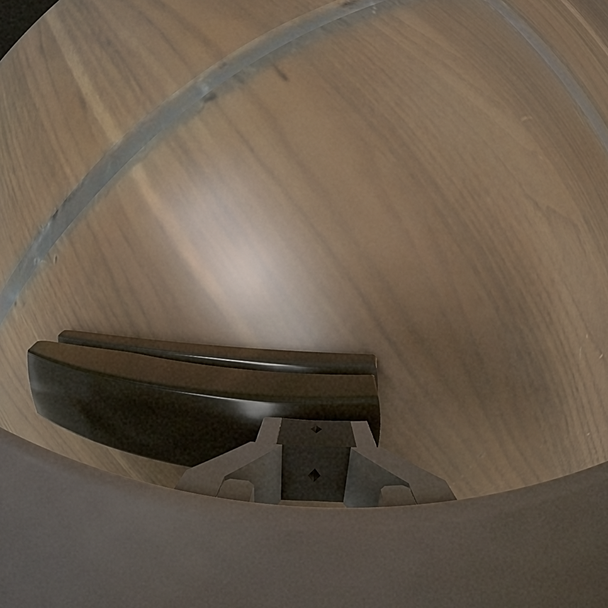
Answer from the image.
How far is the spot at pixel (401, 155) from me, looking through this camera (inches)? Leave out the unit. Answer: 4.8
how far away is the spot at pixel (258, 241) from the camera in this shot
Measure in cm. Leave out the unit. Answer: 12.7
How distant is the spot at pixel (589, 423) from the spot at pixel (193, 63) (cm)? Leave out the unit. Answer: 30.8
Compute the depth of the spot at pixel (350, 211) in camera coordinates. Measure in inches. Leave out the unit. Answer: 4.9
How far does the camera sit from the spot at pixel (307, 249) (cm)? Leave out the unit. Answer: 12.7
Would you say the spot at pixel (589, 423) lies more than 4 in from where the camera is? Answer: Yes.
